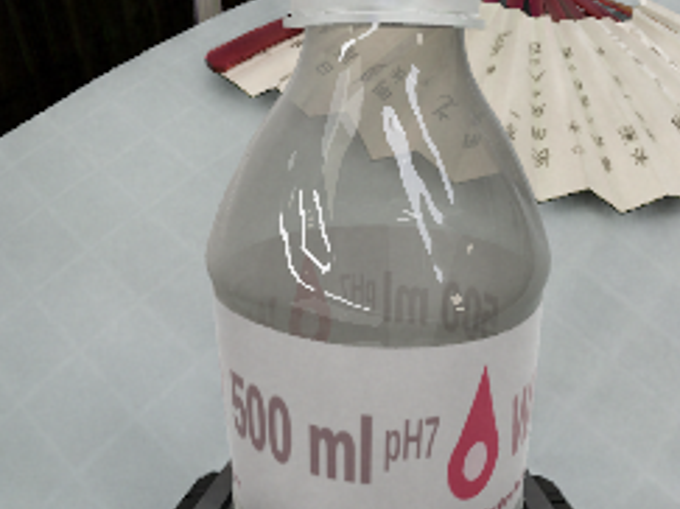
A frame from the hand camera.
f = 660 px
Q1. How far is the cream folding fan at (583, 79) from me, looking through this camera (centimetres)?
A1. ~42.7 cm.

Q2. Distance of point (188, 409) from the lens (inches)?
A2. ~11.1 in.

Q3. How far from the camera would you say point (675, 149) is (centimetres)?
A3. ~39.1 cm.

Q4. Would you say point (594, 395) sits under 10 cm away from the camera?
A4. Nope.

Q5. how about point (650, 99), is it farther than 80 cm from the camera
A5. Nope.

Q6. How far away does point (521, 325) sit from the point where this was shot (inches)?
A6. ~3.6 in.

